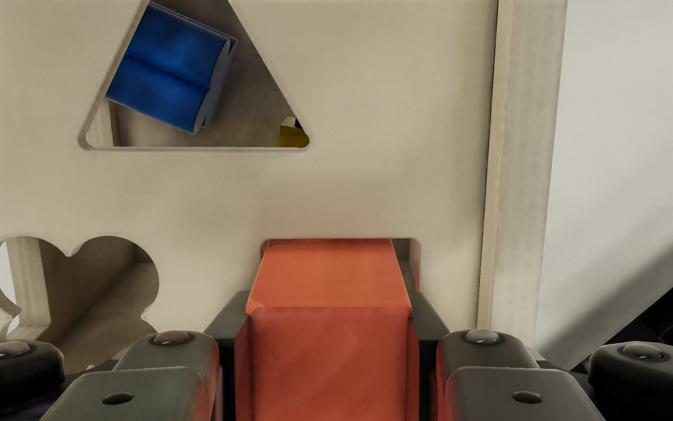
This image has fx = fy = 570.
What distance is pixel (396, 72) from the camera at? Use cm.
11.6 centimetres
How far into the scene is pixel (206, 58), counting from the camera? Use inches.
7.6 inches
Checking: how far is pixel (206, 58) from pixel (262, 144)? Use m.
0.052 metres
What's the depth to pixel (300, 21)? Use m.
0.113 metres
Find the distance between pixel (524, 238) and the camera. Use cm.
11.2 centimetres
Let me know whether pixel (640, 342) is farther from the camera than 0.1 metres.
No
